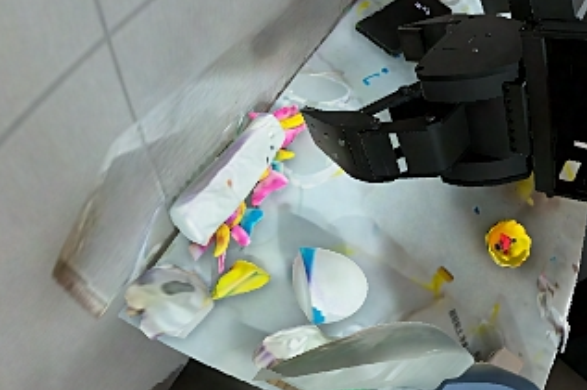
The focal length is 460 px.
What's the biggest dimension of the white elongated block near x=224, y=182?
6.1 in
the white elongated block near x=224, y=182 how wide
2.0 in
